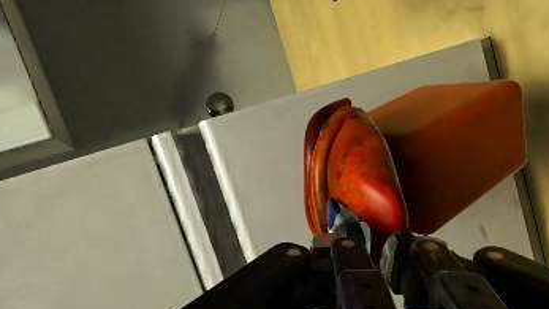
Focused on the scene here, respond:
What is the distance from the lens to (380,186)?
139mm

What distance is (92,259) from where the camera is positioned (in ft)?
0.78

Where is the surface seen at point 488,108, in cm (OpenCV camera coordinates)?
(11.2, -2.3, 20.4)

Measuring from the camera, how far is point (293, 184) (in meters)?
0.28

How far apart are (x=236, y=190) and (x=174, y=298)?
0.274ft

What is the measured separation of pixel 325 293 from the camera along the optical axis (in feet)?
0.38

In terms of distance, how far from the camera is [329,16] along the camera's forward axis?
0.64m

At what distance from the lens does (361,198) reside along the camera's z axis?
0.14 meters

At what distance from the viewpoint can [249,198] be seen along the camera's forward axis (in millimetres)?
272

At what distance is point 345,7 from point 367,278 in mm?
560

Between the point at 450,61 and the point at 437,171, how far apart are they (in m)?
0.20

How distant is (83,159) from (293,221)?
0.15 meters

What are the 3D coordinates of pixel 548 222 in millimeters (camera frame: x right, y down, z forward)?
(287, 73, 397)

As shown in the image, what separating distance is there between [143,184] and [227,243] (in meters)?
0.07

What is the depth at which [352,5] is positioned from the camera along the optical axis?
0.58 m

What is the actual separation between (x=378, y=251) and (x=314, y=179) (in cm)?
3.9

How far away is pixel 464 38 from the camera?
1.398ft

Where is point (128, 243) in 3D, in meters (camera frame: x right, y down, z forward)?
(-0.094, 0.058, 0.247)
